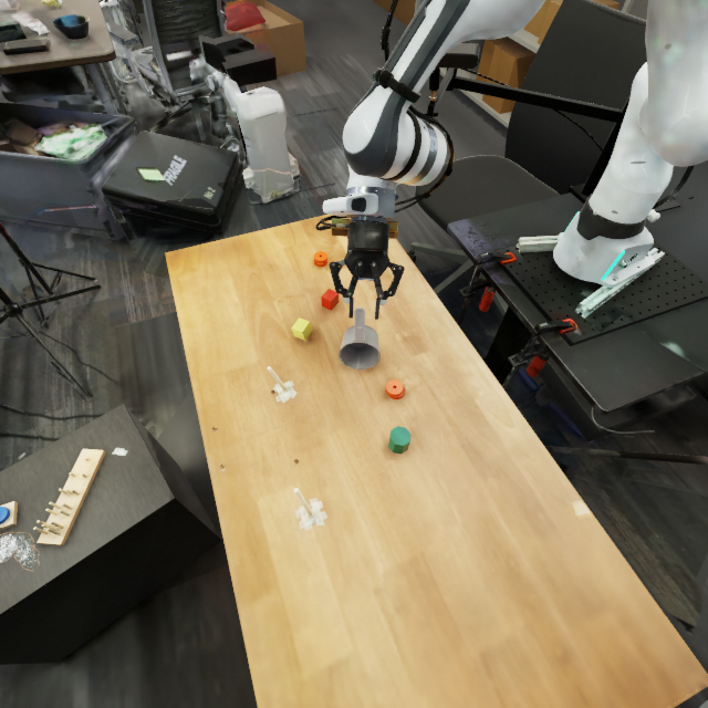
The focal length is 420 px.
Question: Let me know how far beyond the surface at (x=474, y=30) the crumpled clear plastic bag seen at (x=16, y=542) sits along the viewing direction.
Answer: 14.1in behind.

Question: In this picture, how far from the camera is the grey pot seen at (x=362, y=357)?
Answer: 35.5in, roughly.

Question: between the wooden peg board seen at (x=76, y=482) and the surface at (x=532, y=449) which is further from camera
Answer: The wooden peg board seen at (x=76, y=482).

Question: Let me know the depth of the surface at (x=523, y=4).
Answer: Estimated at 20.3in.

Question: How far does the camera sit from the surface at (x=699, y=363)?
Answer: Somewhere near 32.9in.

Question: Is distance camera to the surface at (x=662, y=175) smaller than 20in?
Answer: no

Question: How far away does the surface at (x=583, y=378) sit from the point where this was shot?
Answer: Depth: 32.0in.

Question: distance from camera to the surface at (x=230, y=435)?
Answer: Looks like 31.3in.

